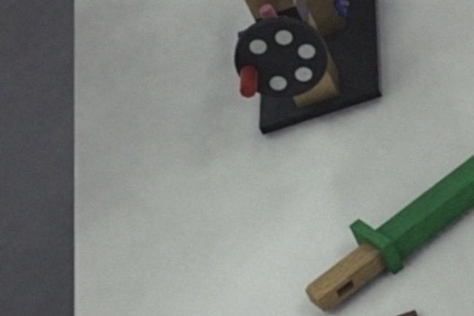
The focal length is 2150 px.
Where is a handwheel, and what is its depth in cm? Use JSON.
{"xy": [268, 45], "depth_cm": 205.8}
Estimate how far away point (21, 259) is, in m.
3.604
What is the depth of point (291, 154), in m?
2.142
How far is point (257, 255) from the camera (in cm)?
203.7
